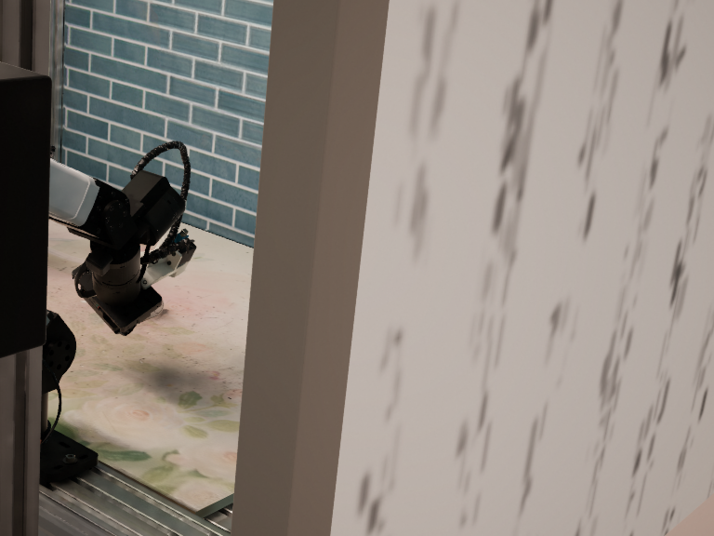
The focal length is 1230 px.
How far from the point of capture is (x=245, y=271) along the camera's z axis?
202.4 cm

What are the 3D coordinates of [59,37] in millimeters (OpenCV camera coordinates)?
(-578, -446, 2389)

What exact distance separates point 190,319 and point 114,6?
0.778m

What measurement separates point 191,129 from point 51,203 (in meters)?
0.954

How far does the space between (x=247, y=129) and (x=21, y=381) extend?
4.167ft

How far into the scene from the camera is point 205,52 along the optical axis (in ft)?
7.134

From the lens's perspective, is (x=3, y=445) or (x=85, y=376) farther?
(x=85, y=376)

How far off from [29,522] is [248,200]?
1265 millimetres

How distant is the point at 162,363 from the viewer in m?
1.644

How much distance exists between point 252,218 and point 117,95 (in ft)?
1.288

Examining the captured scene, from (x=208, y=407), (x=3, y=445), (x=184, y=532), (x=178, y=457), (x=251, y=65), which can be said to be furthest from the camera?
(x=251, y=65)

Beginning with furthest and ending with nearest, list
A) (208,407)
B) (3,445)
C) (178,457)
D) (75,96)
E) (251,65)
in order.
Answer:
(75,96)
(251,65)
(208,407)
(178,457)
(3,445)

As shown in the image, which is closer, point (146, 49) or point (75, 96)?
point (146, 49)

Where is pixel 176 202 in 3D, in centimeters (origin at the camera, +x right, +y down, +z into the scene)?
(-21.5, -7.8, 146.2)

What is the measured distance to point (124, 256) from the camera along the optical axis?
1.412m

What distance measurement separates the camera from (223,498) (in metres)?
1.328

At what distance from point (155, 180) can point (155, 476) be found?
34.3 cm

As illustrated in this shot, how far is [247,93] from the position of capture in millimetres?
2131

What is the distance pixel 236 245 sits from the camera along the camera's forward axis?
214.7 cm

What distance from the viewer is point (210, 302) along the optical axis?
1.872 metres

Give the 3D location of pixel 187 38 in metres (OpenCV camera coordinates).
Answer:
(-0.303, -0.409, 2.196)

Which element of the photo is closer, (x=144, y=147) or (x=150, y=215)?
(x=150, y=215)

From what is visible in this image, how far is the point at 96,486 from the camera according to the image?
132.4cm
